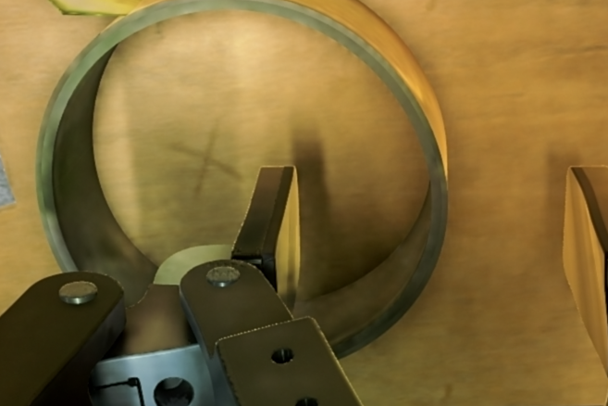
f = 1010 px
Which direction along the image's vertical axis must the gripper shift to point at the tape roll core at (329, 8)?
In the gripper's camera frame, the direction toward the tape roll core at (329, 8) is up.
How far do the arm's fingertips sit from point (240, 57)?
The gap from the gripper tips to point (240, 57) is around 5.7 cm.
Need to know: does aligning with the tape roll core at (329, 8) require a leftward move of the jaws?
Yes
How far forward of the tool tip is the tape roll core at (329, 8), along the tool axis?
In the pointing direction, the distance still to close between the jaws and the tape roll core at (329, 8) is 1.7 cm.
